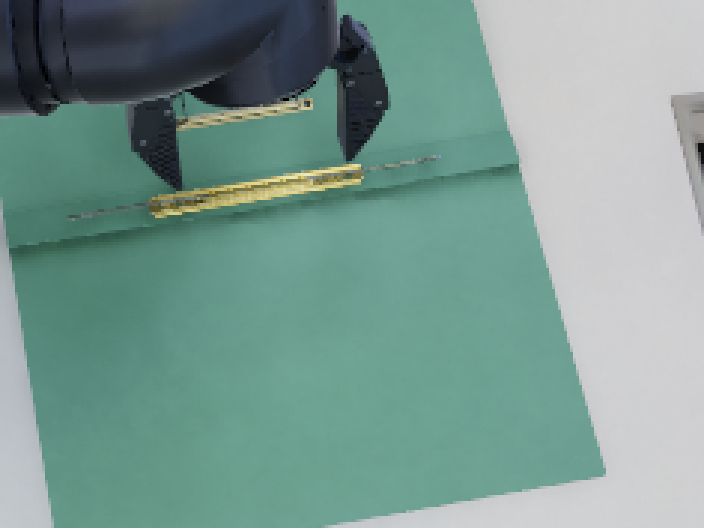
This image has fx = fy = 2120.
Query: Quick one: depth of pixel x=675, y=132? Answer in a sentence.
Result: The distance from the camera to pixel x=675, y=132 is 148 centimetres.
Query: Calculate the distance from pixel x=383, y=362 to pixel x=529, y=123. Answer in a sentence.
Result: The 3D distance between pixel x=383, y=362 and pixel x=529, y=123 comes to 21 centimetres.
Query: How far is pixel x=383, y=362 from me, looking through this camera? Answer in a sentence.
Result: In this image, the depth of pixel x=383, y=362 is roughly 139 centimetres.
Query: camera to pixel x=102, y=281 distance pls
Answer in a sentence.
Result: The distance between the camera and pixel x=102, y=281 comes out to 141 centimetres.
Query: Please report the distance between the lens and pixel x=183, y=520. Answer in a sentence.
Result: The camera sees pixel x=183, y=520 at a depth of 134 centimetres.
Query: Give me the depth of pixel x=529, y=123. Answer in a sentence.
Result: Looking through the camera, pixel x=529, y=123 is about 148 centimetres away.
